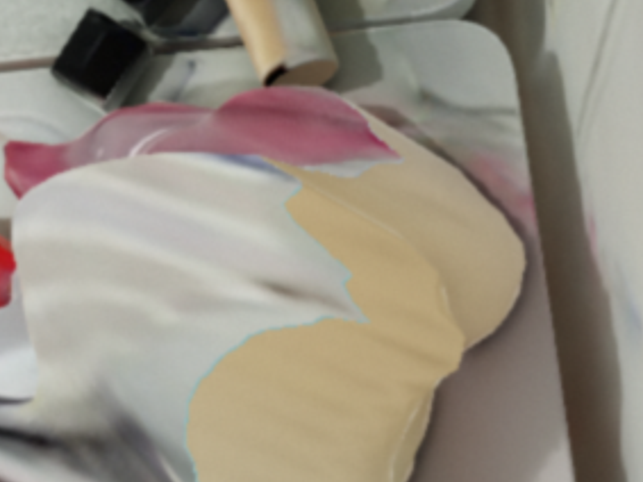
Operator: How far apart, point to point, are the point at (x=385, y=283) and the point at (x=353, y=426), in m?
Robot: The point at (x=385, y=283) and the point at (x=353, y=426) are 0.070 m apart.
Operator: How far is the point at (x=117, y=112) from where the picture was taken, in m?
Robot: The camera is separated from the point at (x=117, y=112) by 0.707 m.
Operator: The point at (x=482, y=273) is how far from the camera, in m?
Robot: Measured from the camera, the point at (x=482, y=273) is 0.678 m away.
